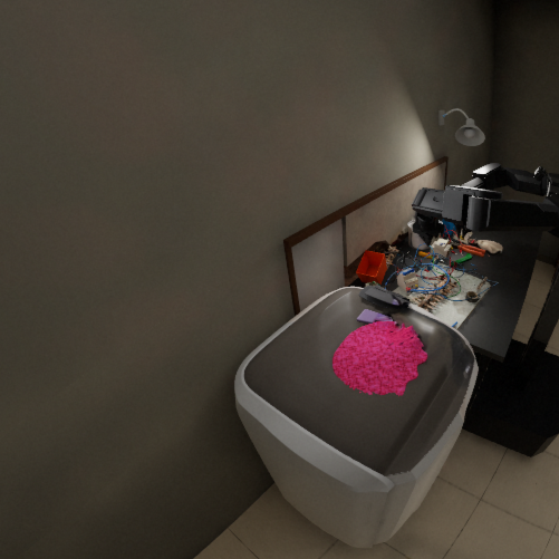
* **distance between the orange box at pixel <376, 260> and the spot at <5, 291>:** 1.249 m
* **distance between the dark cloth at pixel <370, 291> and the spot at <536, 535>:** 1.435 m
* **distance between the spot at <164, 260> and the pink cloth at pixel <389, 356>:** 0.578 m
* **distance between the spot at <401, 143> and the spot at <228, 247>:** 0.942 m
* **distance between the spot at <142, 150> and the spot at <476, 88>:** 2.403 m
